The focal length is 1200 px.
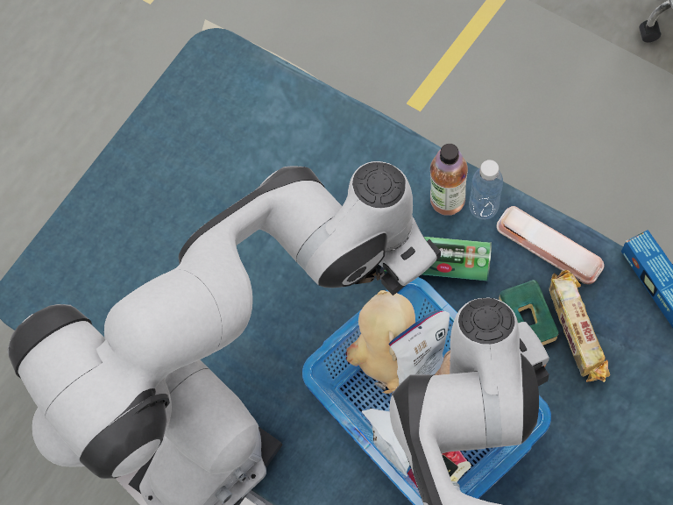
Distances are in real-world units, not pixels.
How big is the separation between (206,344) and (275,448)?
26.02 inches

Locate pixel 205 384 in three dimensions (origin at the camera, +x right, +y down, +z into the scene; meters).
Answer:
(-0.182, 0.184, 1.666)

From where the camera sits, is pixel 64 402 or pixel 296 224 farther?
pixel 296 224

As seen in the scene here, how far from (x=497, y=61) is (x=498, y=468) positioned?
4.854ft

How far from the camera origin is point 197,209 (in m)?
2.192

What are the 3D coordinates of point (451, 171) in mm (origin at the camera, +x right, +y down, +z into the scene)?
(191, -135, 1985)

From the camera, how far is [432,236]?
2143 millimetres

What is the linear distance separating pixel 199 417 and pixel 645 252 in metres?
0.858

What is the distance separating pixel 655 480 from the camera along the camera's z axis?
6.451ft

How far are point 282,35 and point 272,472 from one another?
148.9cm

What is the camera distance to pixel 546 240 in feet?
6.890

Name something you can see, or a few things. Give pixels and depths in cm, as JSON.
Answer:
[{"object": "clear plastic bottle", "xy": [482, 198], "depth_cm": 205.0}, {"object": "blue biscuit box", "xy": [645, 252], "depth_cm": 205.1}, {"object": "brown tea bottle", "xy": [446, 202], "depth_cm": 209.5}, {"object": "yellow biscuit pack", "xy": [563, 287], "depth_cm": 203.0}, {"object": "pink case", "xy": [544, 244], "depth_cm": 209.8}]

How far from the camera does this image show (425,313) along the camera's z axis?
209.3 centimetres

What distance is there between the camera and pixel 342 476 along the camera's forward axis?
2003 millimetres

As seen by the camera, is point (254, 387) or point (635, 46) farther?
point (635, 46)

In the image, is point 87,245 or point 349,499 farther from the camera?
point 87,245

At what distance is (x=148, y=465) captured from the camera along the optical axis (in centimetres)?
200.6

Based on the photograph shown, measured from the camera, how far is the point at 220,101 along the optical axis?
2.268m
